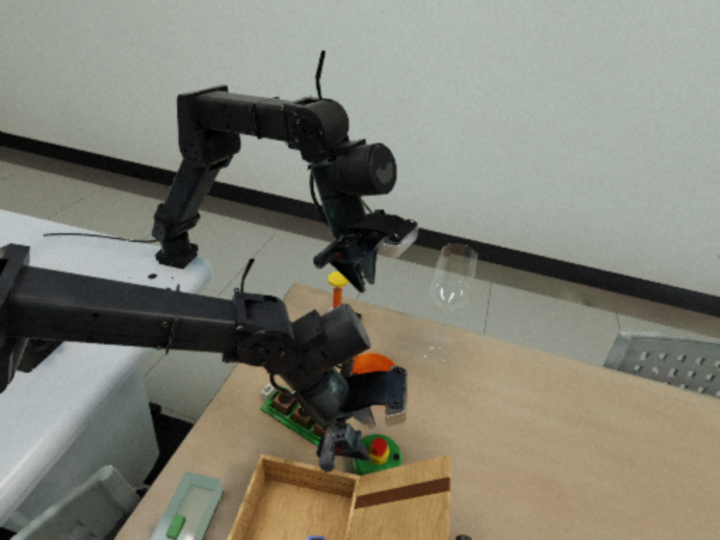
Input: Please report the distance between the lens and the tray near <266, 394>.
1. 4.06 m
2. 1.26 m
3. 0.71 m
4. 2.26 m
Output: 3. 0.71 m
Input: For my depth test, please say which of the stemmed glass near <446, 287> and the point at <558, 267> is the farther object.
1. the point at <558, 267>
2. the stemmed glass near <446, 287>
Output: 1. the point at <558, 267>
Input: Has the translucent rectangular lid near <206, 491> got more than 1 m of space between it and the camera?
1. Yes
2. No
Output: 2. No
Input: Distance of the translucent rectangular lid near <206, 491> relative to the tray near <266, 394>?
1. 0.04 m
2. 0.17 m
3. 0.08 m
Output: 2. 0.17 m
Input: The point at <9, 350>: less than 0.2 m from camera?
1. No
2. Yes
Output: 1. No
Input: I want the one farther from the camera, the point at <283, 137> or the point at <440, 426>.
1. the point at <440, 426>
2. the point at <283, 137>
Output: 1. the point at <440, 426>
